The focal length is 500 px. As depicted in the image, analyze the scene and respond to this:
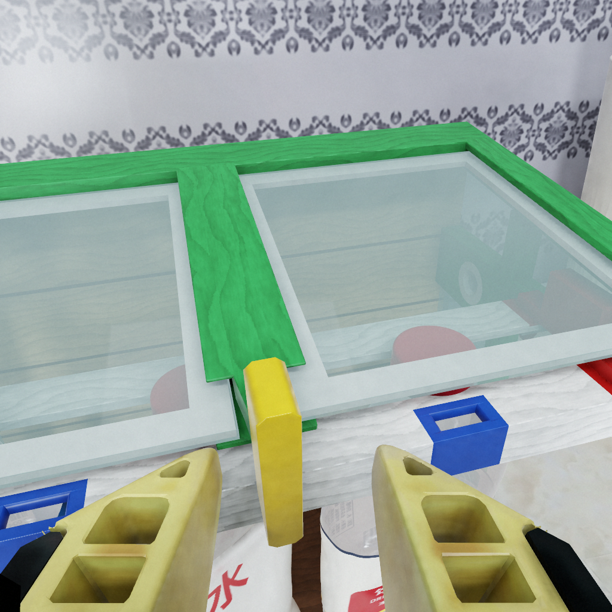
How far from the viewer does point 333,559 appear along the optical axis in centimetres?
21.2

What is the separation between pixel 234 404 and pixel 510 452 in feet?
0.315

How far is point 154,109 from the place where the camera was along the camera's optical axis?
0.520 metres

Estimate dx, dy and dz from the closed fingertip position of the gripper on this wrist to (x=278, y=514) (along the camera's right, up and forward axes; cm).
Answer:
(-0.4, -1.4, 0.2)

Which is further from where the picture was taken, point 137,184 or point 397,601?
point 137,184

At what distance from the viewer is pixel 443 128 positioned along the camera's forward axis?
0.865 feet

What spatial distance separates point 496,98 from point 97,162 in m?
0.508

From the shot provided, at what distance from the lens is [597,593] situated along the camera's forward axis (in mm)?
71

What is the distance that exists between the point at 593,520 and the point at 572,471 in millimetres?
47

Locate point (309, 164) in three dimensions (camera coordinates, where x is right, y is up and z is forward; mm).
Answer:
(2, 67, 236)

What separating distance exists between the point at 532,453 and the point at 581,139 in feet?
1.945

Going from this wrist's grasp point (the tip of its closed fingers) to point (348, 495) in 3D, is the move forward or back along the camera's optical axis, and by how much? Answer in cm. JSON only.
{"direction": "forward", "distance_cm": 4.2}

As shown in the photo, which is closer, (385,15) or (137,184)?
(137,184)

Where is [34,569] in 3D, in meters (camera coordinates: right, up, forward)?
(-0.041, -0.040, 0.076)

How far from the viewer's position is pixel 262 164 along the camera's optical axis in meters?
0.230

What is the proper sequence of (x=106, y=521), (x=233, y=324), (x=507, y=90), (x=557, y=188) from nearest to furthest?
(x=106, y=521), (x=233, y=324), (x=557, y=188), (x=507, y=90)

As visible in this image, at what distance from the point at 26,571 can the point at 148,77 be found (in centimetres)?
52.0

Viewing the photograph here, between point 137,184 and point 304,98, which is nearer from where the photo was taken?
point 137,184

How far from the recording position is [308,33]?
1.681ft

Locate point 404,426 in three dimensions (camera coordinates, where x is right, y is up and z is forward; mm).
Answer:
(32, -38, 159)

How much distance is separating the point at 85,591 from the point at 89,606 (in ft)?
0.049

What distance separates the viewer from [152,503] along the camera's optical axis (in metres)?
0.092

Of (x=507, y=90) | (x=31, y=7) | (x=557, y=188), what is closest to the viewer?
(x=557, y=188)

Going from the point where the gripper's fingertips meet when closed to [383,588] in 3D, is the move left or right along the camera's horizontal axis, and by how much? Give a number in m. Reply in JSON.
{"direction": "right", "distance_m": 0.018}

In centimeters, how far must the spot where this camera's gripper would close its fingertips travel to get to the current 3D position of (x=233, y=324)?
4.5

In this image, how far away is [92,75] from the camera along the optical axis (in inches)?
19.44

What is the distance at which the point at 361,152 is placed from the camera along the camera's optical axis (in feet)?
0.785
